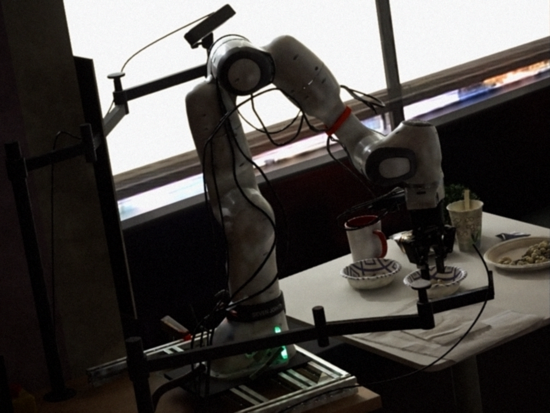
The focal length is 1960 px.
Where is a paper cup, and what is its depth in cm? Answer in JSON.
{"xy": [464, 237], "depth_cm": 486.9}
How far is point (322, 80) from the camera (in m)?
4.158
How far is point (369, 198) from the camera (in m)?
5.656
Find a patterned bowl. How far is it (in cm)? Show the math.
Pixel: (361, 278)
Edges: (344, 277), (401, 269)
Size in pixels = √((401 - 344)² + (277 - 269)²) = 58 px
True size ≈ 13.9 cm
Distance from the camera = focal length · true size / size in pixels = 1960 · 13.9 / 58 = 469.7 cm
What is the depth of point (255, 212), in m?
4.134
